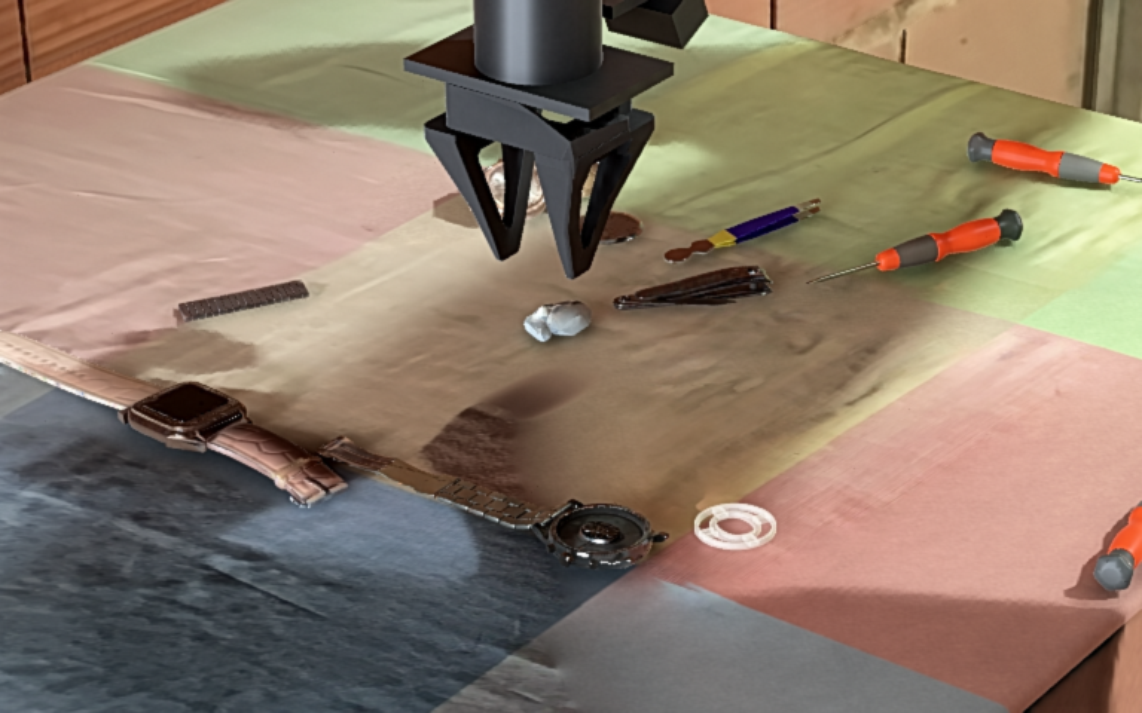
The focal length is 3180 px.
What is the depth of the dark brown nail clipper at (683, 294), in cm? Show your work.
Actual span ≈ 7.9 cm
Opposite edges: (615, 308), (768, 277)
Span in the image = √((768 - 615)² + (308 - 277)²) = 156 px
Depth = focal length × actual span / span in the image = 3180 × 7.9 / 156 = 161.0 cm
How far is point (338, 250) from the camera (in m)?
1.655
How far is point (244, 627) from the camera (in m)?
1.329
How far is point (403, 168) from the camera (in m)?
1.747
